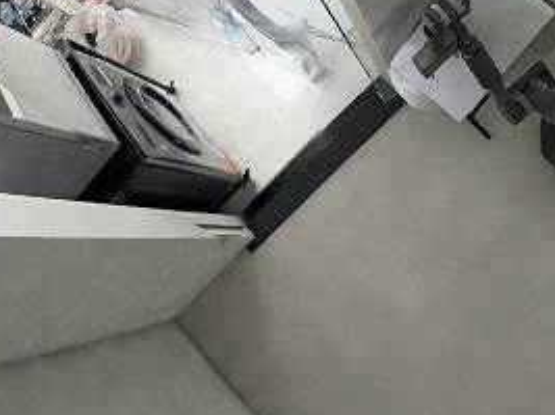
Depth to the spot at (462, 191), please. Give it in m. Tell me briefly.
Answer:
2.27 meters from the camera.
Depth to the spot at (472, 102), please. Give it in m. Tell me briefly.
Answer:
1.47 meters from the camera.
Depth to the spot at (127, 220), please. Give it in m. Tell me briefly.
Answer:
1.70 meters from the camera.
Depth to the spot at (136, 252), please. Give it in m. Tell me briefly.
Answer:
1.75 meters from the camera.
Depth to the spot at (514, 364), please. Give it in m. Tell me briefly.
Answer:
2.16 meters from the camera.
